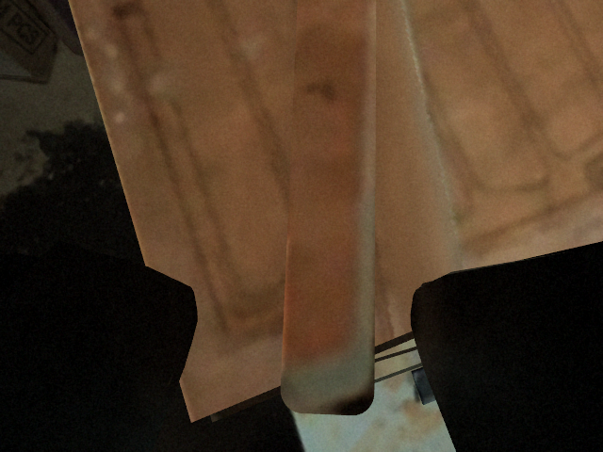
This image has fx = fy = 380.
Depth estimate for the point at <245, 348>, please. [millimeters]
101 mm
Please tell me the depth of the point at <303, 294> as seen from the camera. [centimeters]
8.9 cm
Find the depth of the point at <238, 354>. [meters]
0.101 m
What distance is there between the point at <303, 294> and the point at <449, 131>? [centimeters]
6.5 cm
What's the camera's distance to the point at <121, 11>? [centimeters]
11.9 cm
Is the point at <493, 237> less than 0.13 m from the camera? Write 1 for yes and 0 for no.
1
